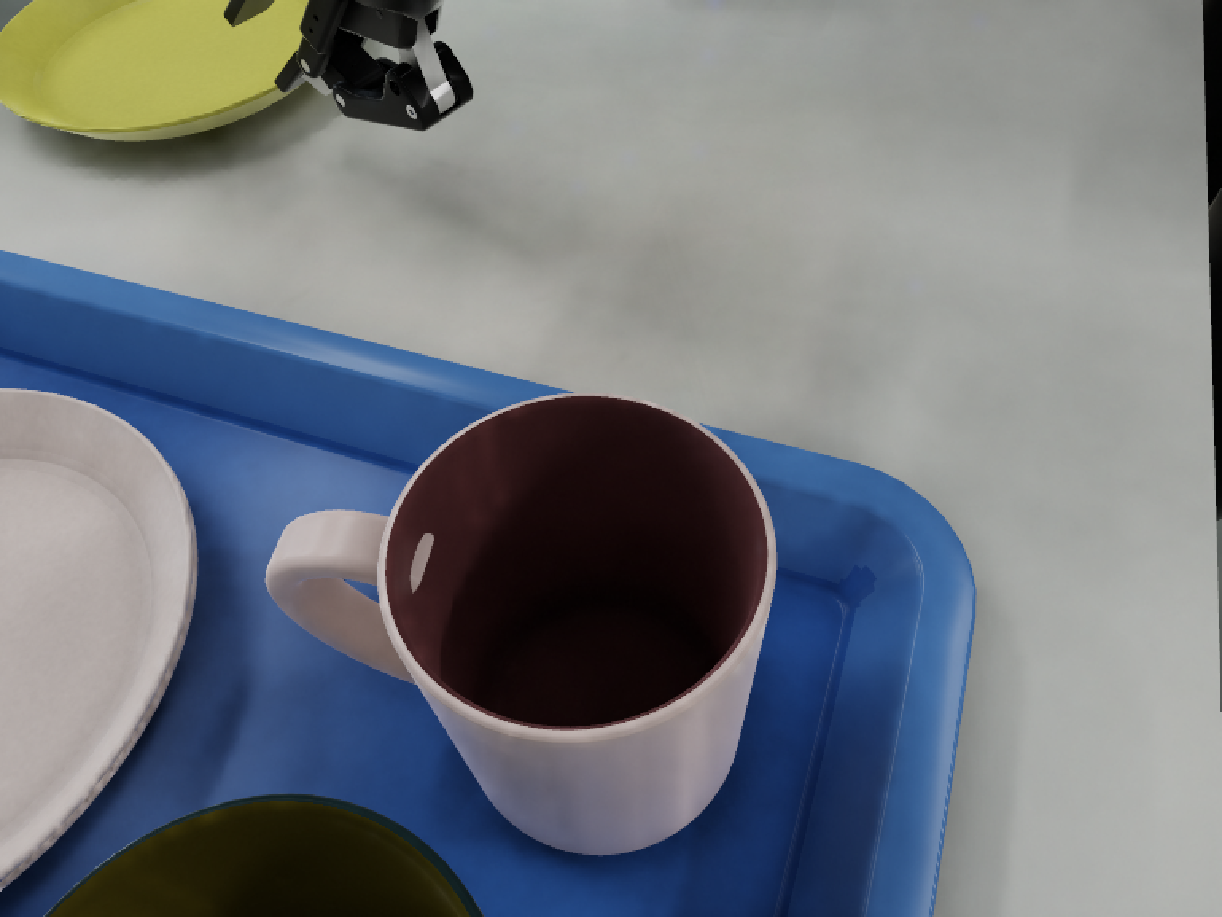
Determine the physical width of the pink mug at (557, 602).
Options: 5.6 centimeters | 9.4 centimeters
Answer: 9.4 centimeters
